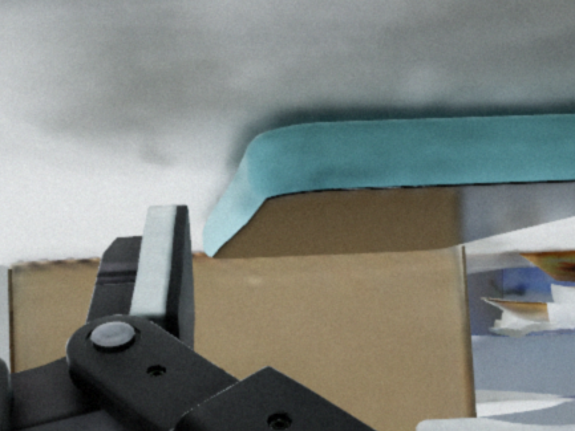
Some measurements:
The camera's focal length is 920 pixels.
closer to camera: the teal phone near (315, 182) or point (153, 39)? point (153, 39)
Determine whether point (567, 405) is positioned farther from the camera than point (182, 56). yes
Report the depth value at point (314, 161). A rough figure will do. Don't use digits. twelve centimetres
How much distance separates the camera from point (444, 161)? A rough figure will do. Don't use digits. thirteen centimetres
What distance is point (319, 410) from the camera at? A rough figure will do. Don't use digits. nine centimetres
